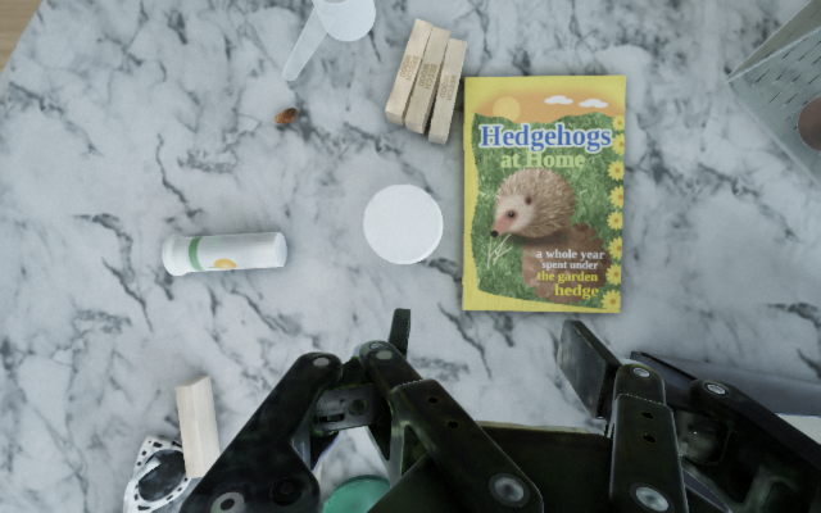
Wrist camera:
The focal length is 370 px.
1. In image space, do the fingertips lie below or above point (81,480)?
above
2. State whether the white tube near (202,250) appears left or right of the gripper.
left
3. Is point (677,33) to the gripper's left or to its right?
right
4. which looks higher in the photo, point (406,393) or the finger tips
the finger tips
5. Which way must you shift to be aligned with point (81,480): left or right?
left
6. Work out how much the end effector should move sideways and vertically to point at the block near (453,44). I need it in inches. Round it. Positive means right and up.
0, 6
